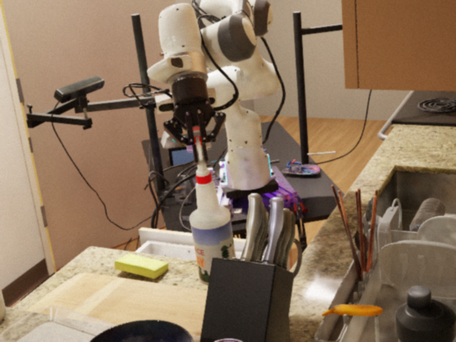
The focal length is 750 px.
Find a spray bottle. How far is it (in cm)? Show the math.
Pixel: (205, 226)
Endpoints: (192, 235), (232, 229)
Apparent span = sqrt((232 - 192)^2 + (235 - 229)^2) = 40 px
Physical span: about 8.5 cm
Depth = focal length * physical span / apparent span = 750 * 8.5 / 40 = 159.4 cm
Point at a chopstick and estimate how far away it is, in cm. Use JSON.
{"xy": [355, 261], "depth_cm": 158.2}
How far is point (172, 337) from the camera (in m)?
1.285
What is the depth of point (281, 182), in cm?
257.5
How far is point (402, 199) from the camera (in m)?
2.380
